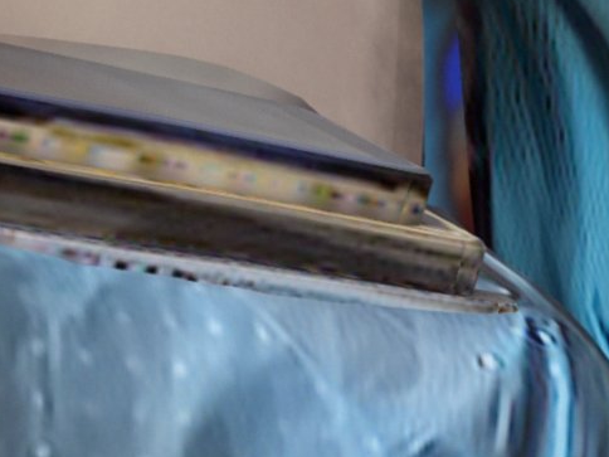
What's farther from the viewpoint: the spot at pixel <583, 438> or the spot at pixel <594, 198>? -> the spot at pixel <594, 198>
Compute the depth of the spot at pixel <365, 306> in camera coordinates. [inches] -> about 20.8 in
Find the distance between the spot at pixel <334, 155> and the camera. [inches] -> about 20.8 in
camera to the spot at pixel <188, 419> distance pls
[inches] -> about 19.2 in
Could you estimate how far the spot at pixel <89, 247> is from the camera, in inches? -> about 19.5 in
